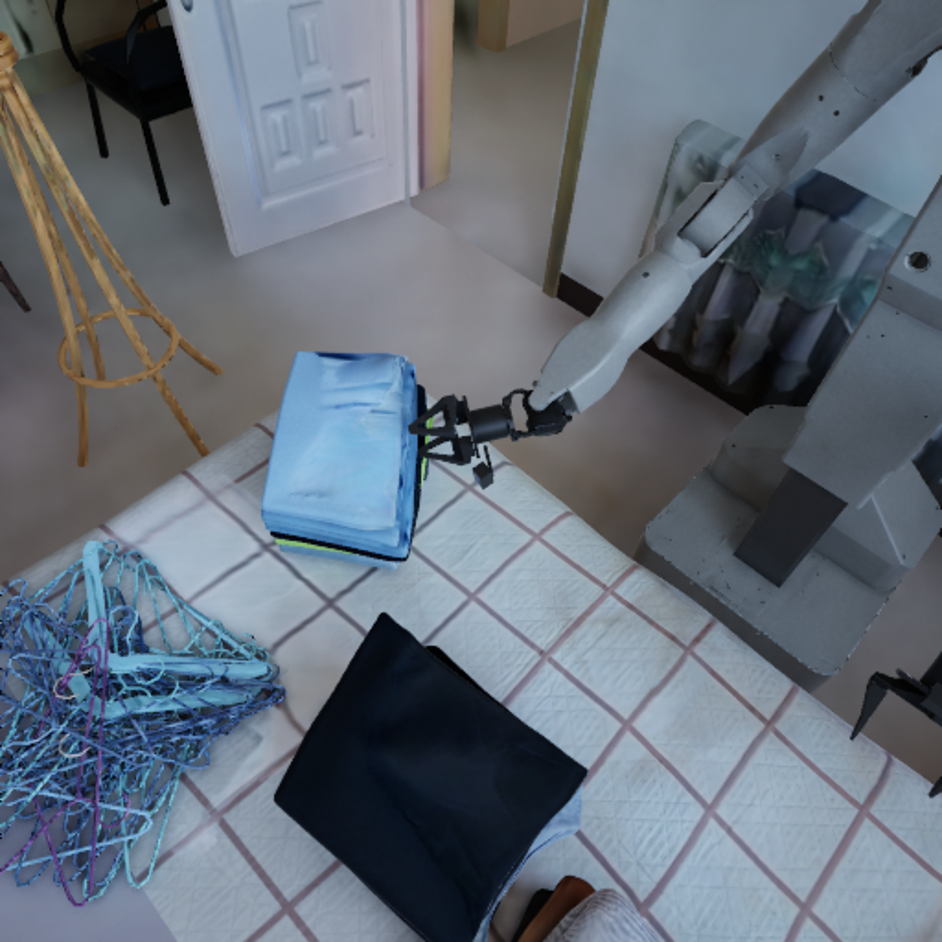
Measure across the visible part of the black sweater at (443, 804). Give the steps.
Physical span ≈ 29.4 cm
Edges: (322, 710), (516, 861)
Span in pixels = √((516 − 322)² + (861 − 710)²) = 246 px
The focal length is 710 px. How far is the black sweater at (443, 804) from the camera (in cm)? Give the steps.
Distance = focal length × physical span ÷ span in pixels = 710 × 29.4 ÷ 246 = 84.9 cm
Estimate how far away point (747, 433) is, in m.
1.708
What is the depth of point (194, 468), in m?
1.385
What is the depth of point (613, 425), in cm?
220.4
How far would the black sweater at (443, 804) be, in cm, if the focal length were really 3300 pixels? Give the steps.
Distance = focal length × physical span ÷ span in pixels = 3300 × 29.4 ÷ 246 = 394.4 cm
